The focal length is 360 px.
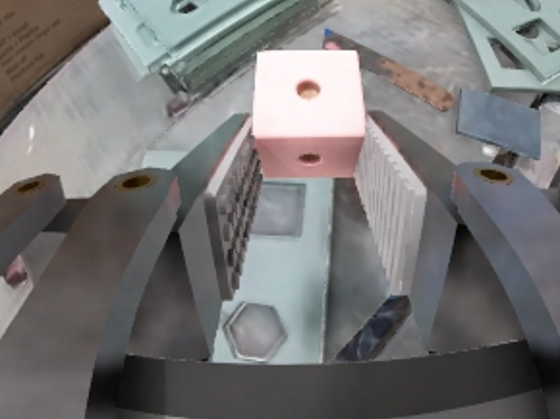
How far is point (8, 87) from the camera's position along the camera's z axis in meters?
0.634

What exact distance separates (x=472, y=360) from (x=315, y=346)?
15.5 cm

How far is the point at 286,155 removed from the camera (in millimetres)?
99

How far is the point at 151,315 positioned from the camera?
4.9 centimetres

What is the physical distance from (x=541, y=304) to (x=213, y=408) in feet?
0.081

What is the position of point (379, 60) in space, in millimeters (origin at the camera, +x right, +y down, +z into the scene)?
(67, -102, 224)

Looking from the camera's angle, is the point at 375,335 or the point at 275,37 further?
the point at 375,335

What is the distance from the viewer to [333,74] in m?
0.093

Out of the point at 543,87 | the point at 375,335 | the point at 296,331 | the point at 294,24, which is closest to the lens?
the point at 296,331

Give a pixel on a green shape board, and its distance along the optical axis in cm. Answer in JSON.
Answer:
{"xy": [557, 10], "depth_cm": 20.5}

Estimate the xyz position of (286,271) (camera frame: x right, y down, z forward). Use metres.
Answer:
(0.003, 0.032, 0.182)

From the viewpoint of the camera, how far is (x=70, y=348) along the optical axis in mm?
20

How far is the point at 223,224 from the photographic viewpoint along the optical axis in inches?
2.30

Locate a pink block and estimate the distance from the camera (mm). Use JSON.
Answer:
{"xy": [323, 91], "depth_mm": 92}

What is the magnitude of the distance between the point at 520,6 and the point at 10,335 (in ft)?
1.144

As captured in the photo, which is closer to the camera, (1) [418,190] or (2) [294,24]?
(1) [418,190]

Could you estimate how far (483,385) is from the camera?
0.020 m

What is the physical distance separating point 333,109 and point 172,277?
0.063 metres

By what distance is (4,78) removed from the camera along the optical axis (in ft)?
2.007
